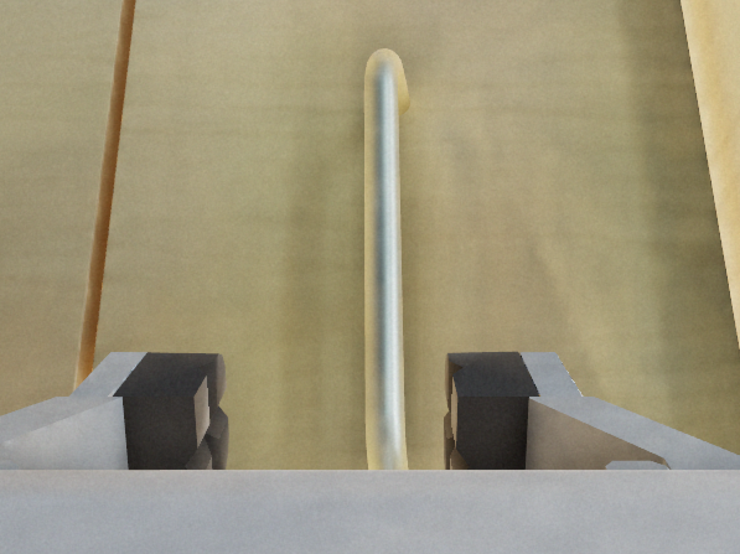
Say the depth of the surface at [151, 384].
0.093 m.
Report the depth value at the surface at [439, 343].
0.182 m.
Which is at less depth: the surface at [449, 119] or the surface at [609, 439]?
The surface at [609, 439].
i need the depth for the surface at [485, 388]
0.092 m.
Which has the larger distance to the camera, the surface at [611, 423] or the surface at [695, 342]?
The surface at [695, 342].
